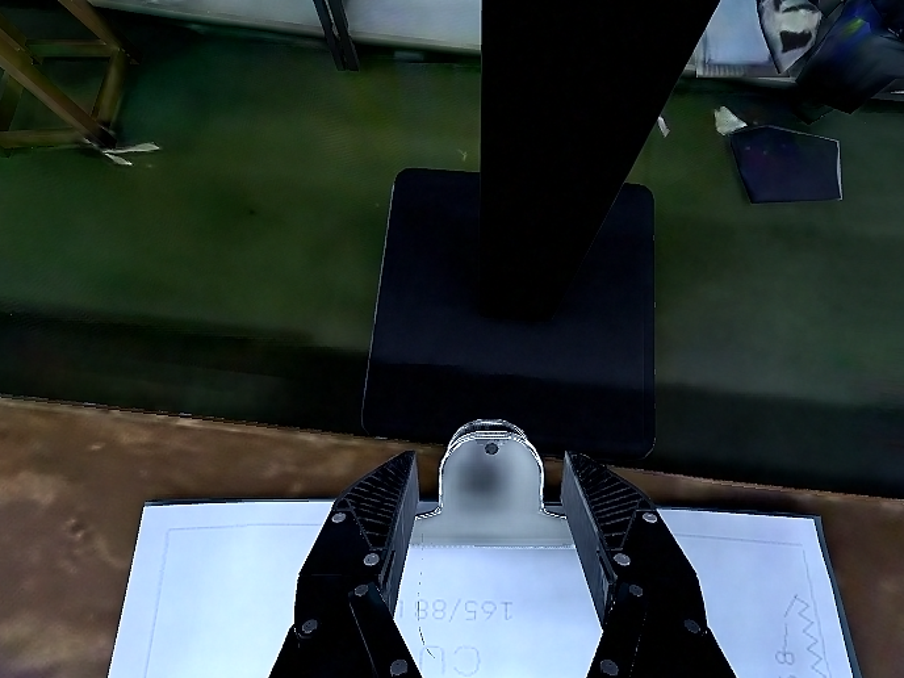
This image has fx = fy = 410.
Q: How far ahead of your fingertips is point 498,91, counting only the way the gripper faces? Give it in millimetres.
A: about 208 mm
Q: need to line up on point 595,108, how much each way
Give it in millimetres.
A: right 89 mm and up 194 mm
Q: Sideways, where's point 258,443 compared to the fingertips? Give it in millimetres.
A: left 126 mm
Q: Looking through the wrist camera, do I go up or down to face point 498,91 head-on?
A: up
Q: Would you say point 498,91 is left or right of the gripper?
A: right
